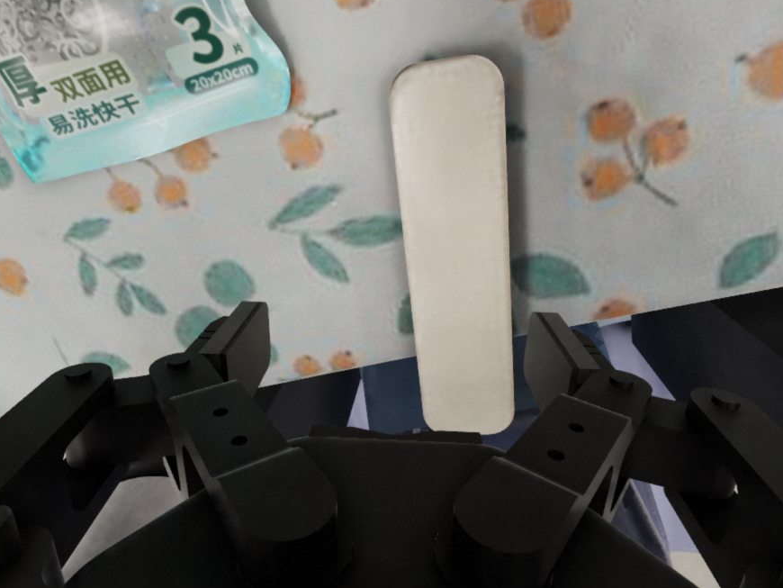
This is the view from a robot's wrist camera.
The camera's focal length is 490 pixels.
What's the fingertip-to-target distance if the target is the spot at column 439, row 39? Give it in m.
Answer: 0.156 m
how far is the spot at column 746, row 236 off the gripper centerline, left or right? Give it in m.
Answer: right: 0.176 m
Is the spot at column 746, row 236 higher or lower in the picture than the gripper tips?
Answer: higher
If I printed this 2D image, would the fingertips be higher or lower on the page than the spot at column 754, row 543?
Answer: higher
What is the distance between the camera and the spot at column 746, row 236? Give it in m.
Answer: 0.251 m
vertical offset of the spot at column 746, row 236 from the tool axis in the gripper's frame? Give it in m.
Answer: up: 0.005 m
